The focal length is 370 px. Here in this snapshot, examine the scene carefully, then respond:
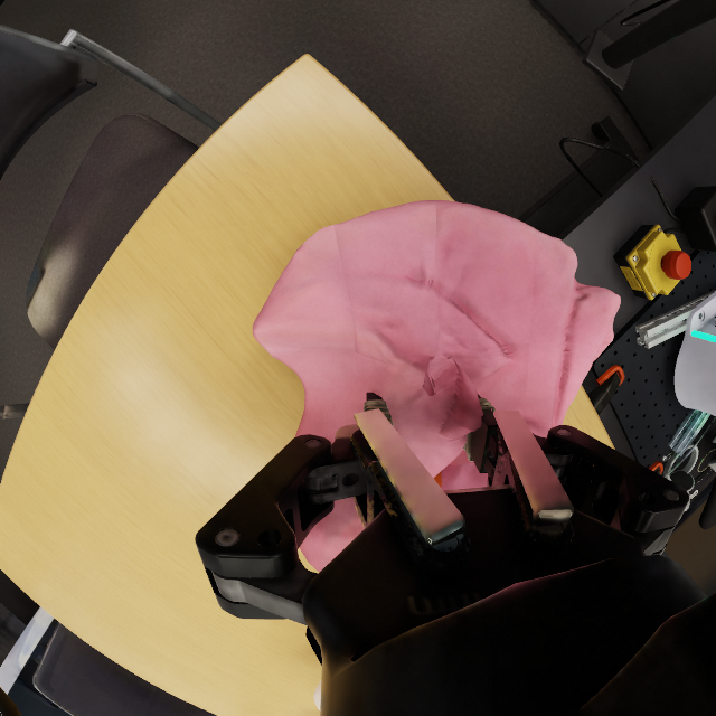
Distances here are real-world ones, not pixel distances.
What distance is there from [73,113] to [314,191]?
168.1 cm

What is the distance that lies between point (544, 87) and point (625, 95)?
34.7 centimetres

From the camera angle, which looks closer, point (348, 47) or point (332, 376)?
point (332, 376)

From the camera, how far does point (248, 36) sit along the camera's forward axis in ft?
3.136

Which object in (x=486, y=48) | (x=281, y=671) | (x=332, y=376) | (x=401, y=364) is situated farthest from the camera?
(x=486, y=48)

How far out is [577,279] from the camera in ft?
1.265

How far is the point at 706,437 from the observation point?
1.478 ft

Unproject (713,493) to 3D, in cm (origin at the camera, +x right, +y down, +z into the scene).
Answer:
(113.4, 43.4, 74.1)

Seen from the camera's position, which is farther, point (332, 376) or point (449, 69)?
point (449, 69)

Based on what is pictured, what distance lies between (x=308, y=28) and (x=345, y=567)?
152.0 centimetres

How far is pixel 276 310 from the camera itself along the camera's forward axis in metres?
0.174

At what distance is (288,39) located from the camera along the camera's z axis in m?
0.968

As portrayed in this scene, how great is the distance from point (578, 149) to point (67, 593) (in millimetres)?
1879

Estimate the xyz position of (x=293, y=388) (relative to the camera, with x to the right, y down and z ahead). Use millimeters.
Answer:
(-47, 23, 271)

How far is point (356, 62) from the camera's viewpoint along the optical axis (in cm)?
100.2

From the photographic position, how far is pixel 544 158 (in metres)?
1.096

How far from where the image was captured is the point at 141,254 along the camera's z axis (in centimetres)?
23.9
